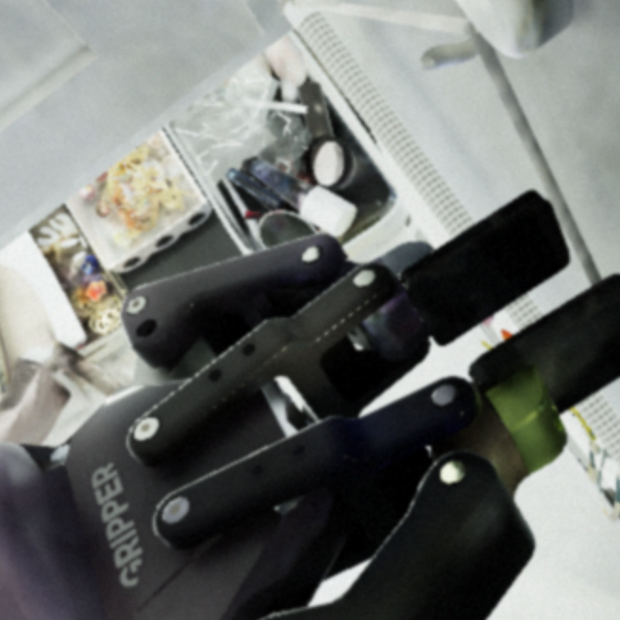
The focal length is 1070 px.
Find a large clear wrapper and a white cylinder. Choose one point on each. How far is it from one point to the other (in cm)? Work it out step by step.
Large clear wrapper: at (208, 123), depth ≈ 99.1 cm
White cylinder: at (320, 214), depth ≈ 94.1 cm
Difference in the image plane ≈ 14.2 cm
Depth difference = 99.1 - 94.1 = 5.0 cm
Total distance = √(difference in the image plane² + depth difference²) = √(14.2² + 5.0²) = 15.1 cm
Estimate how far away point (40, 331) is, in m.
0.943
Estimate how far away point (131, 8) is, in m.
0.389
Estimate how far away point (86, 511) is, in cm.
23.0
